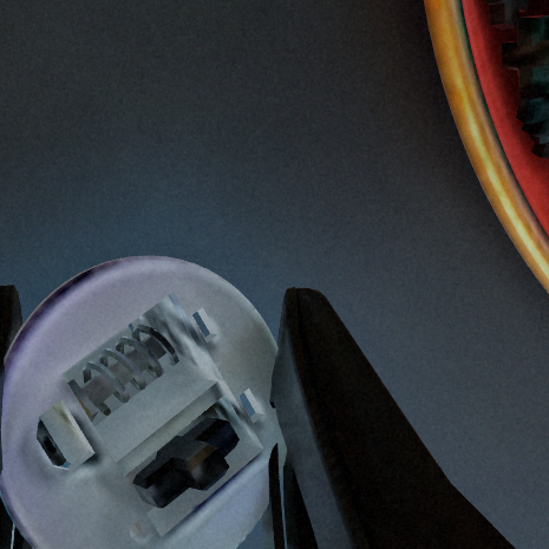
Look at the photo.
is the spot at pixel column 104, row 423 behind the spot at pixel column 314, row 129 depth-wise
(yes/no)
no
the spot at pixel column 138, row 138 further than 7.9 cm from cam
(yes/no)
yes
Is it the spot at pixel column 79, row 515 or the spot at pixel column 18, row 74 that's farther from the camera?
spot at pixel column 18, row 74
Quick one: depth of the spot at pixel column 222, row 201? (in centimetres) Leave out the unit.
17.7
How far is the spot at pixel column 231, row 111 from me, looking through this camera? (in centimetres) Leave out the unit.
17.2
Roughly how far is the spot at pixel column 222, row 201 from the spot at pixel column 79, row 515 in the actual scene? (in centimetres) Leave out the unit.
8.8
